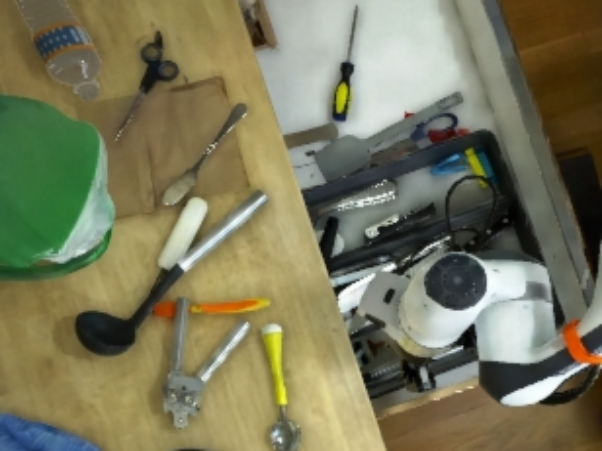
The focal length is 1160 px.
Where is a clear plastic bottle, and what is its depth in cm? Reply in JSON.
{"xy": [55, 38], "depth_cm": 156.5}
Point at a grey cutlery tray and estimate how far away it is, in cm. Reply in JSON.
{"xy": [403, 168], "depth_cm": 184.6}
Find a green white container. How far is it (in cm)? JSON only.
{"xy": [30, 168], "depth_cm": 138.8}
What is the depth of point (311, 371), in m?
1.638
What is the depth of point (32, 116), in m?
1.404
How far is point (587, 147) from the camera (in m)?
2.637
